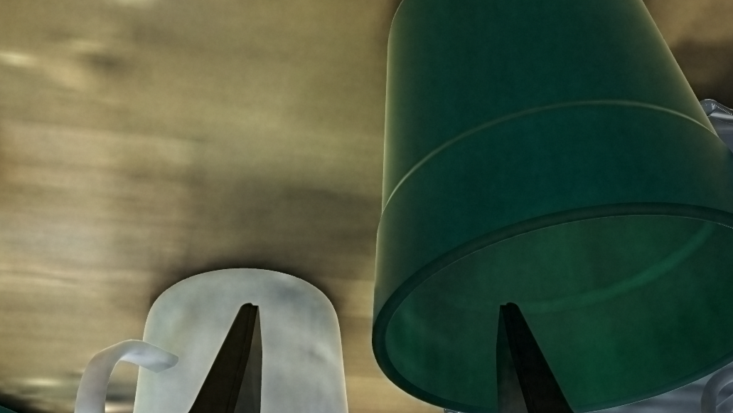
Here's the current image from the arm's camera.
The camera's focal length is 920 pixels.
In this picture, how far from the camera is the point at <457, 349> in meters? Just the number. 0.195
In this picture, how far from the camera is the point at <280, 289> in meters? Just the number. 0.285
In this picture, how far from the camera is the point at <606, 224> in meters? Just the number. 0.209
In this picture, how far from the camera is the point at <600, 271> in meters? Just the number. 0.205
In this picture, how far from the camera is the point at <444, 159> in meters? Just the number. 0.156
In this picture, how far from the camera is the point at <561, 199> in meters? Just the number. 0.138
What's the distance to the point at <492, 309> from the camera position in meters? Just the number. 0.204
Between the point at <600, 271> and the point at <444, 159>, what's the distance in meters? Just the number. 0.067
